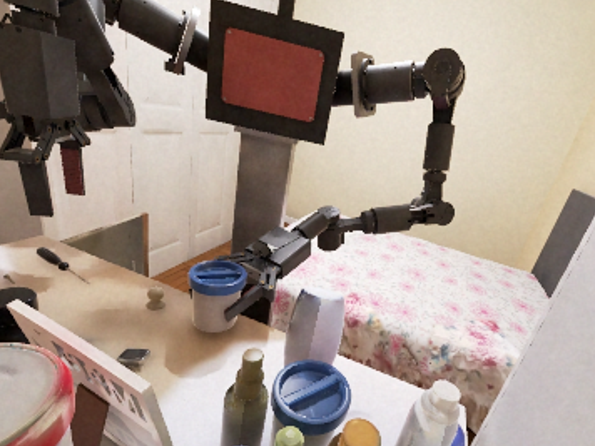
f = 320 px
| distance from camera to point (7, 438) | 19.6 cm |
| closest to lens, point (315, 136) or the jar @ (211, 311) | the jar @ (211, 311) |
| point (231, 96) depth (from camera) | 85.9 cm |
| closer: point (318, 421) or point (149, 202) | point (318, 421) |
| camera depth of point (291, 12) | 84.8 cm |
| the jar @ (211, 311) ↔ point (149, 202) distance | 189.7 cm |
